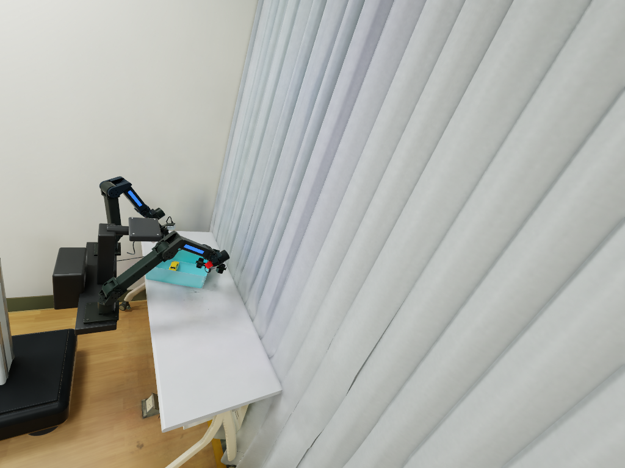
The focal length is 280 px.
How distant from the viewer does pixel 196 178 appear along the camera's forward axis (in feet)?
6.829

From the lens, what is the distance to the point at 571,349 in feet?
1.671

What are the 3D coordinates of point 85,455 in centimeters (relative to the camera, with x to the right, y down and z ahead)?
(-116.1, 113.3, 144.7)

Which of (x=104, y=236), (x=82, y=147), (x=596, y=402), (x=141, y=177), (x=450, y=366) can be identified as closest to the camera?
(x=596, y=402)

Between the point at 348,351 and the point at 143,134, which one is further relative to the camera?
the point at 143,134

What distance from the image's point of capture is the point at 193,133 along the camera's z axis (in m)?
1.911

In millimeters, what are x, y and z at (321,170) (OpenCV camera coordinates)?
(38, -257, 1144)

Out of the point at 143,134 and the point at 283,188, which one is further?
the point at 143,134

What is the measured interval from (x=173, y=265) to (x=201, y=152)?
0.820 metres

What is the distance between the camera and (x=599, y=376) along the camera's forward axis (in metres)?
0.498

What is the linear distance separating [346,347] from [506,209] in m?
0.656

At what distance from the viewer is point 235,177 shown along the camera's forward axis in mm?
1927

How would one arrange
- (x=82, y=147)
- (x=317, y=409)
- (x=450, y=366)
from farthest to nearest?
(x=82, y=147) > (x=317, y=409) > (x=450, y=366)

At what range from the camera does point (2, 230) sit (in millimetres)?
1687

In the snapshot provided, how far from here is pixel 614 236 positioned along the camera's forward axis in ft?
1.587

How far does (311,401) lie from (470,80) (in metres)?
1.201

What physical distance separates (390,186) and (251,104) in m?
1.255

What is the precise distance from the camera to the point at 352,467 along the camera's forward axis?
3.069ft

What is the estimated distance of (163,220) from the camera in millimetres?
2133

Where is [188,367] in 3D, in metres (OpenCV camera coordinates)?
(-0.555, 0.596, 1.267)

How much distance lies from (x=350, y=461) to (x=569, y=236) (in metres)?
0.948

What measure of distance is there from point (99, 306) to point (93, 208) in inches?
38.21

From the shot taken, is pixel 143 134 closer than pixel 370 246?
No
